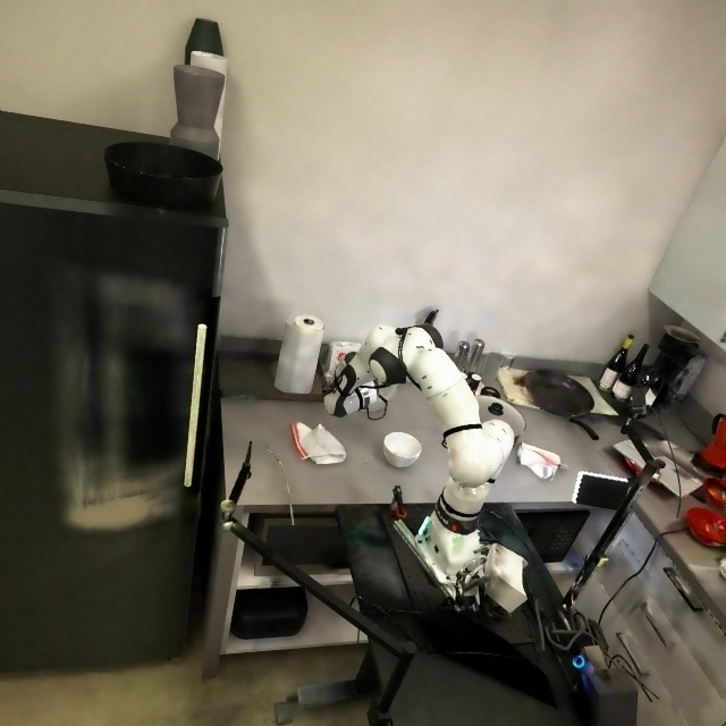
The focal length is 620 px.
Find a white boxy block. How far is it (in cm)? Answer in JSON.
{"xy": [496, 584], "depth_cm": 151.6}
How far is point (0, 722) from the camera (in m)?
2.035
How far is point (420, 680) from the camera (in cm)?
143.9
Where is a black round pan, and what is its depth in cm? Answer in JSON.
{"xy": [163, 163], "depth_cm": 164.1}
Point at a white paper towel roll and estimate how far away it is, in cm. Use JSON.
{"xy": [289, 372], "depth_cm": 227.9}
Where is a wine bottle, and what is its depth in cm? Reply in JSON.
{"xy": [607, 377], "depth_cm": 286.7}
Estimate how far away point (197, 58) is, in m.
1.681
